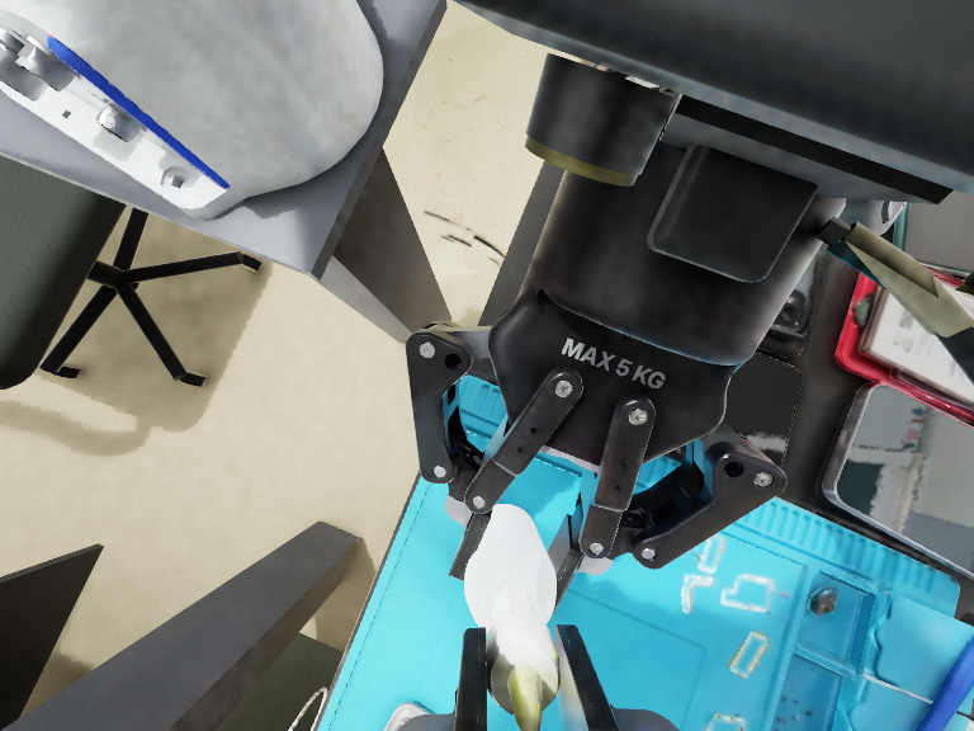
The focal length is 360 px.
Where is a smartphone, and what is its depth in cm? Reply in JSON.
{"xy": [869, 470], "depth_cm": 20.0}
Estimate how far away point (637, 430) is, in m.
0.118
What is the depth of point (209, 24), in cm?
14.0
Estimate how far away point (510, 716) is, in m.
0.192
